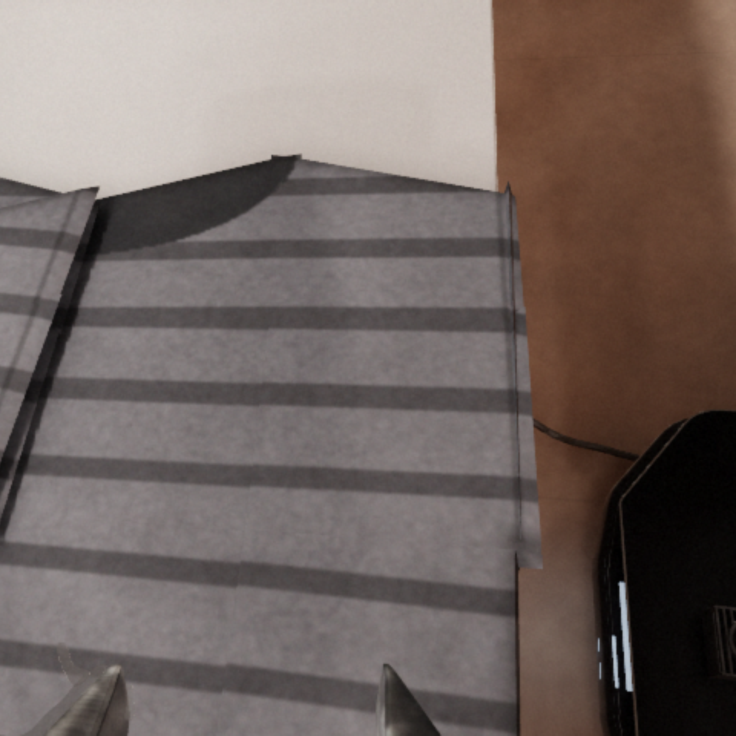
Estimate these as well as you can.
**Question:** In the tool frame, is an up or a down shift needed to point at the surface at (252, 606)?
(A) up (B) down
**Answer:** B

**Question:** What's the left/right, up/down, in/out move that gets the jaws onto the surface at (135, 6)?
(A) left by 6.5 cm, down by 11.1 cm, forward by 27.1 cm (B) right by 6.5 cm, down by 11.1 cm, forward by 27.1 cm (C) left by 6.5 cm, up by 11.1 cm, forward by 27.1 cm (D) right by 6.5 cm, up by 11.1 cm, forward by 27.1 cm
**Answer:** C

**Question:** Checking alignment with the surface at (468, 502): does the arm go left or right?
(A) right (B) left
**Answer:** A

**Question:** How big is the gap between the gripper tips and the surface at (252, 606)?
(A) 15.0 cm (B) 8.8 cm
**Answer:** B

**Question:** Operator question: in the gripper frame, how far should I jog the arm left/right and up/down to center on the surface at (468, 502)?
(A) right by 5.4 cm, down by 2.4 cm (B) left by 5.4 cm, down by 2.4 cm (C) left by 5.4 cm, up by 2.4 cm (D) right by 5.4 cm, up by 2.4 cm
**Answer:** A

